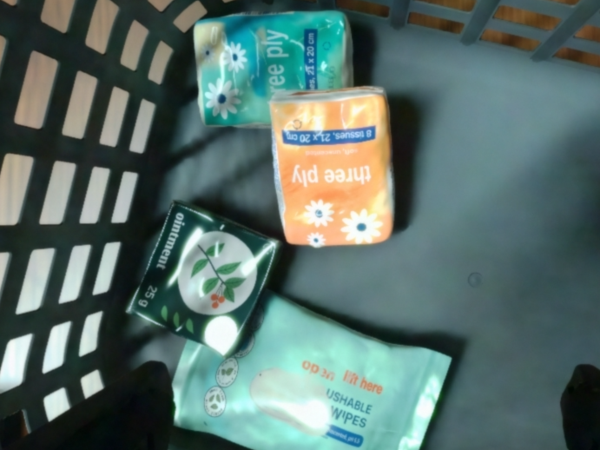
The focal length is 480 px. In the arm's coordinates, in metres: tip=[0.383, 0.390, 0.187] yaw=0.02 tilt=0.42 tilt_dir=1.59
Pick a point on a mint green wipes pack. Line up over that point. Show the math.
Mint green wipes pack: pixel (365, 411)
Going straight down, the gripper lands at: (363, 273)
Error right in the picture ≈ 0.001 m
Error up in the picture ≈ -0.059 m
Picture right, in the arm's axes = (cos(yaw), sin(yaw)) = (cos(0.02), sin(0.02)) = (1.000, 0.020)
Picture up, in the arm's axes = (-sin(yaw), cos(yaw)) = (-0.020, 1.000)
Move = error right * picture right + error up * picture up = 0.001 * (1.000, 0.020) + (-0.059) * (-0.020, 1.000) = (0.002, -0.059) m
Target = tip + move = (0.383, 0.390) + (0.002, -0.059) = (0.385, 0.331) m
Length of the move = sqrt(0.002^2 + (-0.059)^2) = 0.059 m
Lined up already (within 0.02 m)? 0.059 >= 0.02, so no
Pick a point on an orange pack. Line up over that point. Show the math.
Orange pack: pixel (325, 189)
Going straight down, the gripper lands at: (363, 273)
Error right in the picture ≈ -0.018 m
Error up in the picture ≈ 0.043 m
Picture right, in the arm's axes = (cos(yaw), sin(yaw)) = (cos(0.02), sin(0.02)) = (1.000, 0.020)
Picture up, in the arm's axes = (-sin(yaw), cos(yaw)) = (-0.020, 1.000)
Move = error right * picture right + error up * picture up = -0.018 * (1.000, 0.020) + 0.043 * (-0.020, 1.000) = (-0.019, 0.043) m
Target = tip + move = (0.383, 0.390) + (-0.019, 0.043) = (0.364, 0.433) m
Length of the move = sqrt((-0.019)^2 + 0.043^2) = 0.047 m
Lined up already (within 0.02 m)? 0.047 >= 0.02, so no
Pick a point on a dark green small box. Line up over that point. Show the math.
Dark green small box: pixel (221, 283)
Going straight down, the gripper lands at: (363, 273)
Error right in the picture ≈ -0.070 m
Error up in the picture ≈ -0.003 m
Picture right, in the arm's axes = (cos(yaw), sin(yaw)) = (cos(0.02), sin(0.02)) = (1.000, 0.020)
Picture up, in the arm's axes = (-sin(yaw), cos(yaw)) = (-0.020, 1.000)
Move = error right * picture right + error up * picture up = -0.070 * (1.000, 0.020) + (-0.003) * (-0.020, 1.000) = (-0.070, -0.004) m
Target = tip + move = (0.383, 0.390) + (-0.070, -0.004) = (0.313, 0.386) m
Length of the move = sqrt((-0.070)^2 + (-0.004)^2) = 0.070 m
Lined up already (within 0.02 m)? 0.070 >= 0.02, so no
